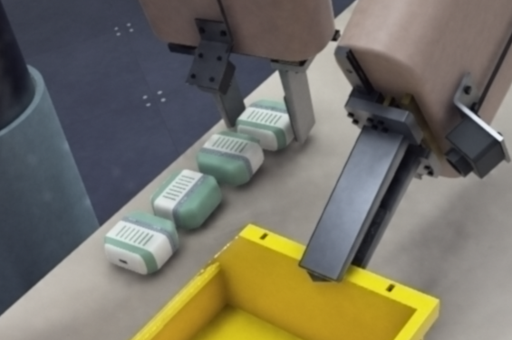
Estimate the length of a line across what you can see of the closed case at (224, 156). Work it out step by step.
Actual span ~ 5.0 cm
Endpoints: (198, 151), (259, 164)
Apparent span = sqrt((259 - 198)**2 + (164 - 151)**2) = 62 px
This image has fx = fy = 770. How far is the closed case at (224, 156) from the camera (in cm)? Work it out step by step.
Distance = focal length * actual span / apparent span = 770 * 5.0 / 62 = 62.1 cm
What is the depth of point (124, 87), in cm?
235.6
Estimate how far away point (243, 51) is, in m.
0.547
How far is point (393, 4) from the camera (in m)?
0.368
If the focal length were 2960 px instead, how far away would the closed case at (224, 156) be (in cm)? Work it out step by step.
Distance = focal length * actual span / apparent span = 2960 * 5.0 / 62 = 238.7 cm
